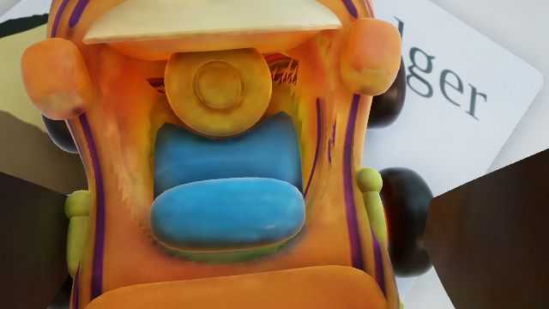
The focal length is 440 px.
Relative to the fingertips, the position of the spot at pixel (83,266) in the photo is lower.
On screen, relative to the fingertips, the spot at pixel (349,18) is higher.
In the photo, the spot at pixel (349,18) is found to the right of the gripper.
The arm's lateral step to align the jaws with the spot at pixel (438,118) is 5.9 centimeters to the right.
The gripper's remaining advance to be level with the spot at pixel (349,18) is 1.3 centimeters.
